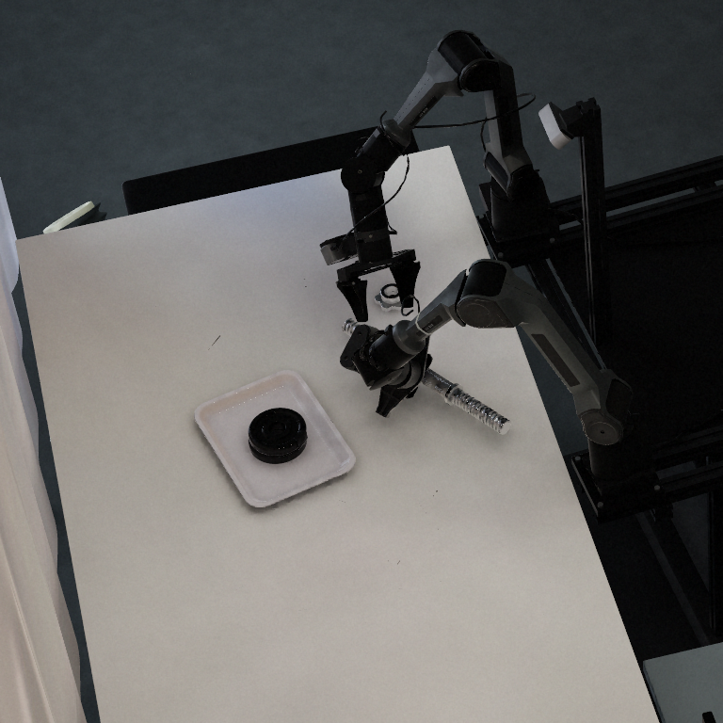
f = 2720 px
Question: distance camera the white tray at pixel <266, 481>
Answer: 4.37 meters.

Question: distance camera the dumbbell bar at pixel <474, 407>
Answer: 4.36 meters.

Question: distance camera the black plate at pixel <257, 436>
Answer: 4.40 meters.

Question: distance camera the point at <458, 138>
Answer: 6.06 meters.

